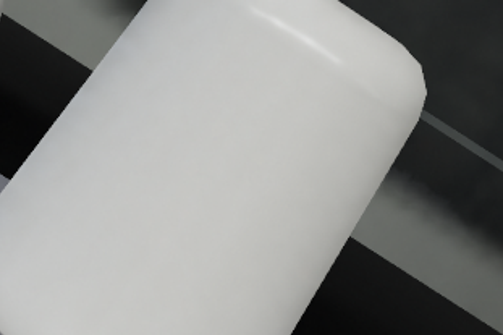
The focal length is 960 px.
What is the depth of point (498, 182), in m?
0.446
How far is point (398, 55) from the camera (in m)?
0.188
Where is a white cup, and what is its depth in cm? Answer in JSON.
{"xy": [238, 175], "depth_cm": 18.5}
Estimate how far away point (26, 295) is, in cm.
20.0
